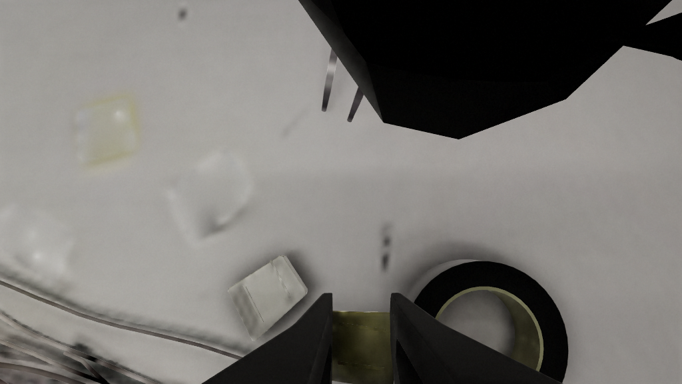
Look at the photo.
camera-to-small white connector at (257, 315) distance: 15.6 cm
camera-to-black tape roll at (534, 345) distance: 14.7 cm
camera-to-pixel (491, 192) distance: 17.2 cm
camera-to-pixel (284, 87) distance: 17.8 cm
